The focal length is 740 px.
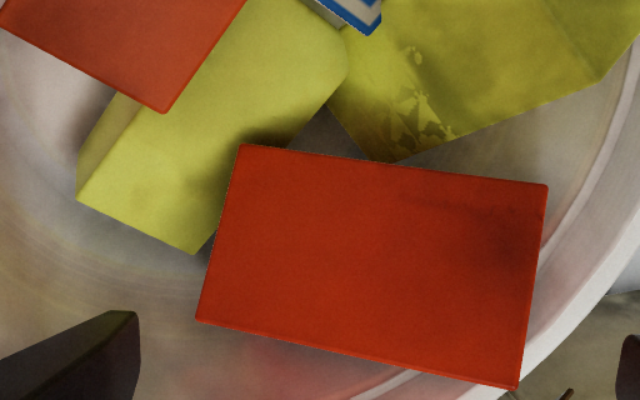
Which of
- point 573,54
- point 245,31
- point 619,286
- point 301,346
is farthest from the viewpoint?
point 619,286

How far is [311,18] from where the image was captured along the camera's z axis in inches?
5.29

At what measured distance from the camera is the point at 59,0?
107 mm

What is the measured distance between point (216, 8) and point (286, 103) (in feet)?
0.103

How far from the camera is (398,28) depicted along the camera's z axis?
128 mm

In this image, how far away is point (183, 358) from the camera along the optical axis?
0.502 ft

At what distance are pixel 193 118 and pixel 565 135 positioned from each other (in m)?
0.076

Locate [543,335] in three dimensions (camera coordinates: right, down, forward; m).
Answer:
(0.045, 0.028, 0.150)

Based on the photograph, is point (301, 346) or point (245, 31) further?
point (301, 346)

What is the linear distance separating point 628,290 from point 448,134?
15.2cm

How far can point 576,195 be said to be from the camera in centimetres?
14.9

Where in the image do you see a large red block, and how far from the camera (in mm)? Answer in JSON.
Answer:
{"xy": [400, 258], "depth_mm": 130}

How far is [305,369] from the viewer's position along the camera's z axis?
158 millimetres

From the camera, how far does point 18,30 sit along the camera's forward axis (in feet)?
0.350

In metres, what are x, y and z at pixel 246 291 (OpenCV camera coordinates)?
(-0.013, 0.017, 0.135)

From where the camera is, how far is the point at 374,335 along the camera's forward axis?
127 millimetres

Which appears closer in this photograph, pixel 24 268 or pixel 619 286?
pixel 24 268
